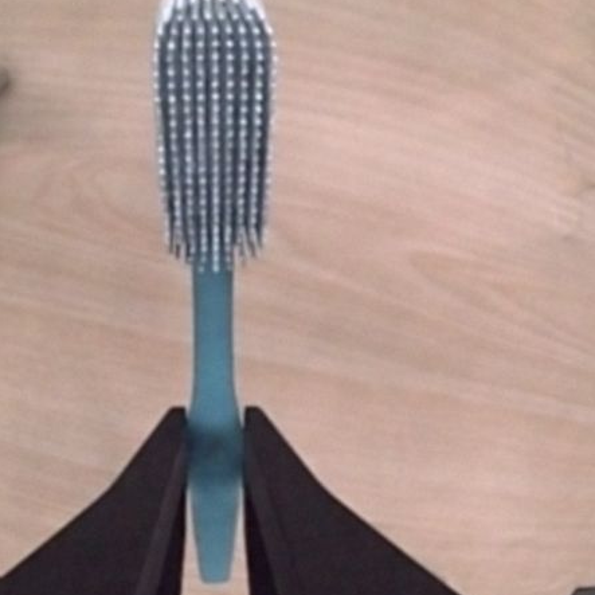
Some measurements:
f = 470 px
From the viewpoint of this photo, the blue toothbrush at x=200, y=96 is 0.034 m away.
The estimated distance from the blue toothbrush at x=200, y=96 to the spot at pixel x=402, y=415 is 0.228 m.
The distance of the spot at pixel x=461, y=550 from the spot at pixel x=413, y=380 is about 0.128 m.
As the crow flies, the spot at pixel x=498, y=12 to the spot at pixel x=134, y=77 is 0.196 m.
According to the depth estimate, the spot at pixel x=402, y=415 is 0.240 m from the camera.
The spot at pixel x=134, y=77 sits 0.197 m from the camera.
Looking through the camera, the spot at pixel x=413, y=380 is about 0.237 m away.
